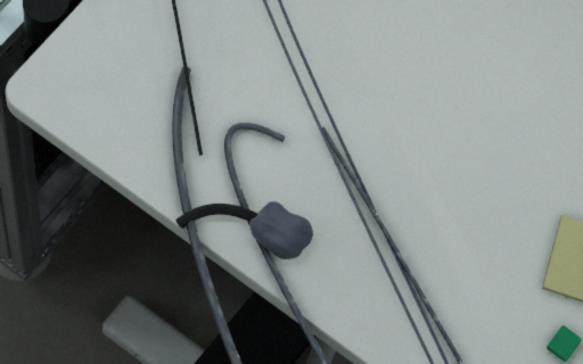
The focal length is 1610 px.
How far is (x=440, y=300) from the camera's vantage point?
1338 millimetres

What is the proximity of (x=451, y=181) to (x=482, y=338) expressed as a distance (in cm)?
14.1

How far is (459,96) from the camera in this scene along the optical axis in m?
1.414

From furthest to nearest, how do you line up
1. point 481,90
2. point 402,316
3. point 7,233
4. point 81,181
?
point 81,181 > point 7,233 > point 481,90 > point 402,316

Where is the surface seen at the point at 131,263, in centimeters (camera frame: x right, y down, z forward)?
(-21.7, 11.1, 218.9)

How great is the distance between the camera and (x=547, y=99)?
1.422 m

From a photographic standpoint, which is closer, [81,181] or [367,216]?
[367,216]

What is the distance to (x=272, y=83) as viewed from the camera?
139.9 centimetres

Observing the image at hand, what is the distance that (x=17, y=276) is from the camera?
2102mm

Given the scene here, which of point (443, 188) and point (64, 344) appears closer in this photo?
point (443, 188)

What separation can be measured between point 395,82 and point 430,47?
0.161 feet

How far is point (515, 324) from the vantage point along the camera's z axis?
4.387ft

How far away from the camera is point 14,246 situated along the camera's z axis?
1.946 metres

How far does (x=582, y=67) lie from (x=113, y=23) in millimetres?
418

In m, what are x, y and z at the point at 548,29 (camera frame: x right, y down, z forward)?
(0.231, -0.138, 1.450)

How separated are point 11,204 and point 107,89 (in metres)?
0.470

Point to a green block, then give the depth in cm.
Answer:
(566,339), 133.0 cm

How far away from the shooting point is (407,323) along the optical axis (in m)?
1.327
